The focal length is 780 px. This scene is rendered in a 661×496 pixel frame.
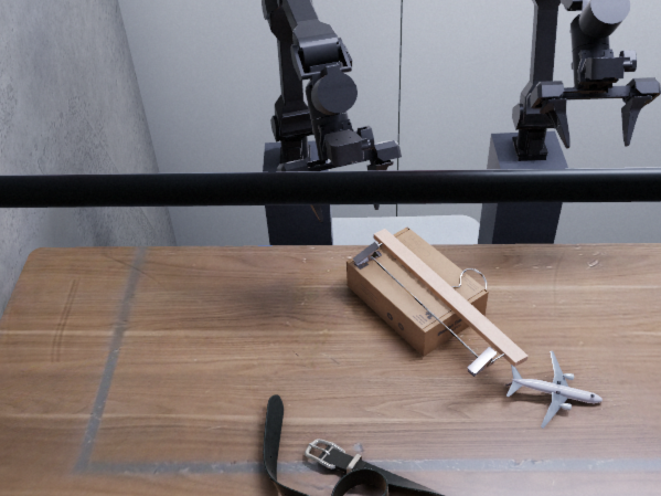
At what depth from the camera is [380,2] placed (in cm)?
205.7

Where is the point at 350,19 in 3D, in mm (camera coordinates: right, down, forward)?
(53, -612, 2093)

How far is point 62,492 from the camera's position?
1.140 meters

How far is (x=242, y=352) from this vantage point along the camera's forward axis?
1311mm

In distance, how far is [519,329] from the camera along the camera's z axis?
1323 mm

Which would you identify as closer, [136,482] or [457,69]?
[136,482]

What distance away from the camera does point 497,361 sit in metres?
1.276

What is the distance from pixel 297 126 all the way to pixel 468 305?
0.531 meters

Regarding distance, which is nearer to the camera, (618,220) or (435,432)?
(435,432)

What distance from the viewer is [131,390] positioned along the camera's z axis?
1.265 metres

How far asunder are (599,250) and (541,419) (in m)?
0.403

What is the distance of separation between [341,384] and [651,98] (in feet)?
2.143

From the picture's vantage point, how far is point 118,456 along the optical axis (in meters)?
1.178

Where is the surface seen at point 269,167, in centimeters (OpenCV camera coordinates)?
(-13.0, -17.2, 167.1)

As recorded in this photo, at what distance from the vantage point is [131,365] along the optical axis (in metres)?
1.302

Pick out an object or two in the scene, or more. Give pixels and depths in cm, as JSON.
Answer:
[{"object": "black belt", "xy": [352, 466], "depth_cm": 112.6}, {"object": "small grey toy", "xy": [564, 391], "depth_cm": 120.1}, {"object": "cardboard box", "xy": [424, 333], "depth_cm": 124.9}, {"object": "light wooden bar", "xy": [406, 256], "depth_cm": 134.9}]

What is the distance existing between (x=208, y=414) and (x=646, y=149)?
5.590 ft

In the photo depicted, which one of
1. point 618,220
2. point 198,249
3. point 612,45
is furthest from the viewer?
point 618,220
